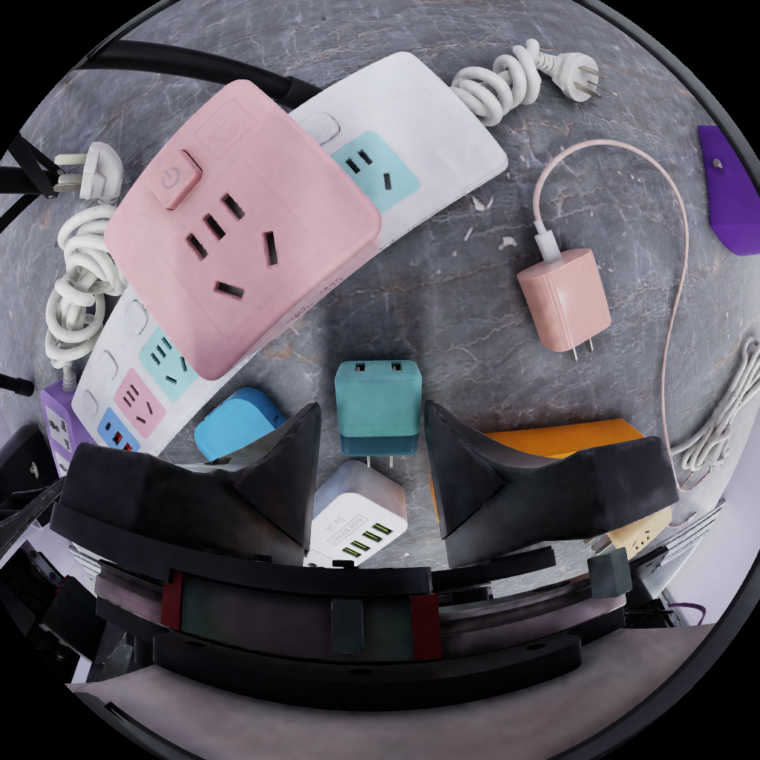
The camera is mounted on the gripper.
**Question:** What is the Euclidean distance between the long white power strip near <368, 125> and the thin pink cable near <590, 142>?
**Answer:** 0.119 metres

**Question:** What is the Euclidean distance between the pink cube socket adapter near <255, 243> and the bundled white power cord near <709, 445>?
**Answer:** 0.382 metres

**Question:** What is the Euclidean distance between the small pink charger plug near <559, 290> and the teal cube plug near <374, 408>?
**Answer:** 0.105 metres

